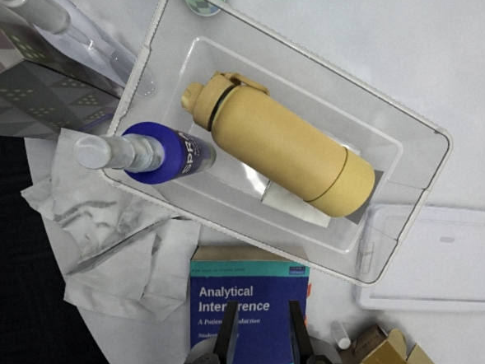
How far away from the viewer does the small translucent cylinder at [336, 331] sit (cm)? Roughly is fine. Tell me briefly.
31cm or so.
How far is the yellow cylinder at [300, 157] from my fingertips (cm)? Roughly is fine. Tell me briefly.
Roughly 15cm.
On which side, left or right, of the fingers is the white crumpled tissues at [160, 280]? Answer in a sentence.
It's left for the white crumpled tissues at [160, 280].
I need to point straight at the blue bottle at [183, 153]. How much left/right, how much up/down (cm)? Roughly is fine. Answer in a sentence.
You'd go 7cm left and 11cm up.
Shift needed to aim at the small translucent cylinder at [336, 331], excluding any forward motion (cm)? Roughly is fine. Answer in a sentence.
Adjust 13cm right and 18cm down.
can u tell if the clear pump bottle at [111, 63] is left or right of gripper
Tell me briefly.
left
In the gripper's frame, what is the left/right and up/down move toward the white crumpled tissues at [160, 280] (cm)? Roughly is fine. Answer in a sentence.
It's 17cm left and 7cm down in the gripper's frame.
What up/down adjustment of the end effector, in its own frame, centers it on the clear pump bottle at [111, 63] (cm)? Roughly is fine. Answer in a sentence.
Move 22cm up.
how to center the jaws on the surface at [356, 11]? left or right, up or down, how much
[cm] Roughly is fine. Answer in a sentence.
Correction is 15cm right and 37cm up.
